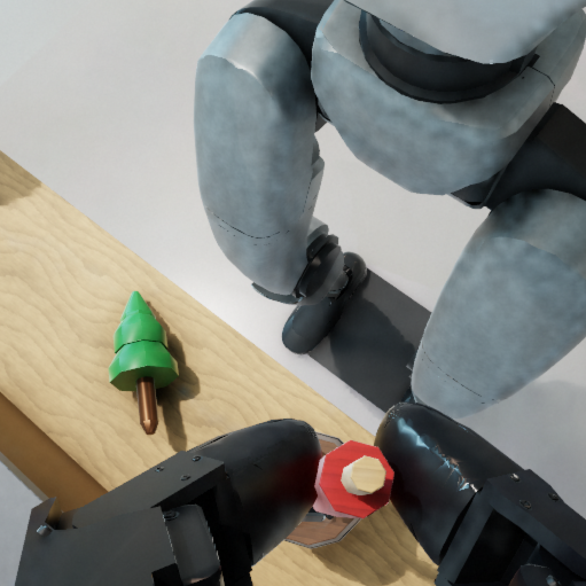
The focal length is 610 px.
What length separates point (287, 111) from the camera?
41.9cm

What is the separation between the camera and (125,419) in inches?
11.07

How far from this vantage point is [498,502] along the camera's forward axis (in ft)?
0.35

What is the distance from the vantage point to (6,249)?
12.22 inches

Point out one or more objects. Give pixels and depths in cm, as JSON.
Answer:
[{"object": "fir", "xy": [141, 330], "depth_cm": 26.9}]

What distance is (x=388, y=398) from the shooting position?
3.355 feet

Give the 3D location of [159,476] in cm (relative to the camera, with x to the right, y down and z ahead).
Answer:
(-2.4, 3.4, 11.1)

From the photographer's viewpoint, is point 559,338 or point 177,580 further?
point 559,338

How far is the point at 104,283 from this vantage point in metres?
0.30

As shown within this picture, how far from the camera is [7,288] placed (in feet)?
1.00

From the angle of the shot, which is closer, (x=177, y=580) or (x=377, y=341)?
(x=177, y=580)

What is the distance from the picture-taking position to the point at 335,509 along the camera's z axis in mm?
117

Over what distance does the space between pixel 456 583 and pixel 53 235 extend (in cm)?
26.1

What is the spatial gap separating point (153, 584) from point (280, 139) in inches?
15.16

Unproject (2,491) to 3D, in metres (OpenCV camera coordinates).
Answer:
(-0.101, 0.069, 0.211)

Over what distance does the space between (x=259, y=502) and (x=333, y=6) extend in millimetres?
312

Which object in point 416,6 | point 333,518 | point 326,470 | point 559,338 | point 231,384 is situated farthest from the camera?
point 559,338

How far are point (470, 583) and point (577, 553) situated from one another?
1.07 inches
